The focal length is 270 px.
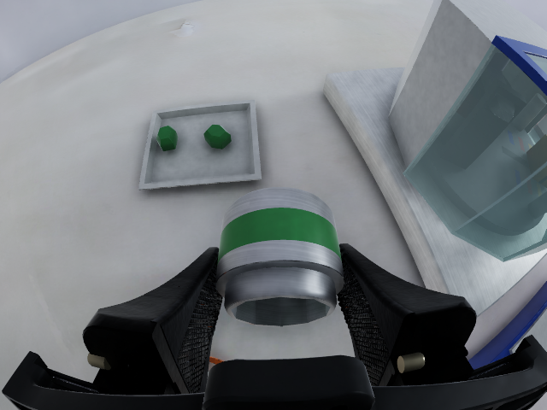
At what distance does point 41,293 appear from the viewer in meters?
0.142

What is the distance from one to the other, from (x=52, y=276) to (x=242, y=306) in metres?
0.151

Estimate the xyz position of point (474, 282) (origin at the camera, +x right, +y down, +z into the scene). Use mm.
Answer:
(125, 48, 134)

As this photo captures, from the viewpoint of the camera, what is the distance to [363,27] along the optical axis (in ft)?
0.936

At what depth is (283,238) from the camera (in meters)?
0.092

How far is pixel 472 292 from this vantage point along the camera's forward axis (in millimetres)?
131

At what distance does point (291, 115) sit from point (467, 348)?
0.718 feet

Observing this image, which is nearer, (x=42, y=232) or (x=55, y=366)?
(x=55, y=366)

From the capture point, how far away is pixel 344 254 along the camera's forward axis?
10.8 centimetres

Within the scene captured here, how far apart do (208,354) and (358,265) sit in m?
0.066

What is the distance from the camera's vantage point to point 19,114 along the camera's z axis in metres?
0.220

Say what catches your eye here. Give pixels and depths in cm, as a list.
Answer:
- ore (220, 133): 18.1 cm
- jar (267, 241): 9.2 cm
- dish (194, 161): 18.6 cm

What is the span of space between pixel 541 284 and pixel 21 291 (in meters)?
0.429

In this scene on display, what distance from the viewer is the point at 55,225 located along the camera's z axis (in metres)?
0.165

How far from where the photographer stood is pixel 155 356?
53 mm

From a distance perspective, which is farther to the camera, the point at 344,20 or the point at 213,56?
the point at 344,20

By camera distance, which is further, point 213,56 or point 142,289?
point 213,56

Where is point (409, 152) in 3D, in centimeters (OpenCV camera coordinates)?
(8.8, -3.4, 16.0)
